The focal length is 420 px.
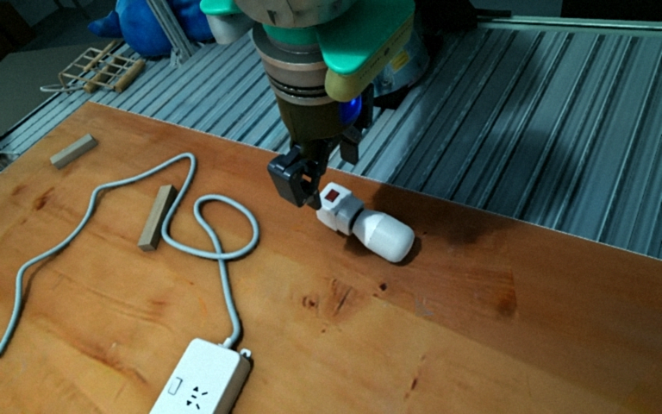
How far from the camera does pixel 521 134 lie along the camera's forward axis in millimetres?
617

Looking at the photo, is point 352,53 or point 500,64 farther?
point 500,64

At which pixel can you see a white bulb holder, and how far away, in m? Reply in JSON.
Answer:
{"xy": [333, 215], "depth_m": 0.514}

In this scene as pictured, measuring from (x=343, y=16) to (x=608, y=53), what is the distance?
570 millimetres

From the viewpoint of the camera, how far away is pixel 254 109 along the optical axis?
0.82 meters

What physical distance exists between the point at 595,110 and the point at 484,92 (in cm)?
15.8

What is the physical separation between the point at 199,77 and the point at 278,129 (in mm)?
332

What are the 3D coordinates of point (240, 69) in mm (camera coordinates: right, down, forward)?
(-200, -305, 938)

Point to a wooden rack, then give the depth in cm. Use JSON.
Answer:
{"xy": [127, 76], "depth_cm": 103.1}

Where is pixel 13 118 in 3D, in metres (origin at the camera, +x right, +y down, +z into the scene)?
(-1.190, -0.331, 1.583)

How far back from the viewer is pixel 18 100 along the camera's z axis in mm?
1677

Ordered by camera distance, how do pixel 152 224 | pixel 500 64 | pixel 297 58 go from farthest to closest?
pixel 500 64, pixel 152 224, pixel 297 58

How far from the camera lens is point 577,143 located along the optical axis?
0.56m

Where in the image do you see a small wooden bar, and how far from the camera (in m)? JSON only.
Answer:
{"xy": [159, 204], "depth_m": 0.685}

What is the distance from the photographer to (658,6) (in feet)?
4.34

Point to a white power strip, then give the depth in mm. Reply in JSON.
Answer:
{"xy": [210, 386], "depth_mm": 453}

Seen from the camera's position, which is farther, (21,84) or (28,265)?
(21,84)

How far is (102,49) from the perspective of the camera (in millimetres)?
1775

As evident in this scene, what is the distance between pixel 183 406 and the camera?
447mm

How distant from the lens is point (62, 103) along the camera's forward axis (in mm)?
1081

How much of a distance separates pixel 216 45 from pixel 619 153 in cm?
89.9
